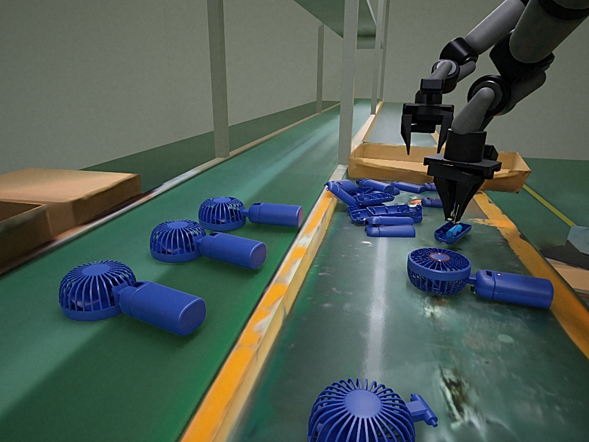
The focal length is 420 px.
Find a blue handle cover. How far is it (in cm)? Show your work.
Pixel: (382, 221)
Endpoints: (364, 221), (413, 221)
Apparent size = 413 - 364 = 49 px
Physical size ~ 9.5 cm
Distance = focal length * physical size / apparent size = 420 * 9.5 / 49 = 81.4 cm
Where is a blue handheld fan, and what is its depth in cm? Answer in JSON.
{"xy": [164, 304], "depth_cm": 42.3}
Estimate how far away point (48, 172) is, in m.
0.93
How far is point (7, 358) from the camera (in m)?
0.41
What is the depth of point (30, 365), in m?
0.40
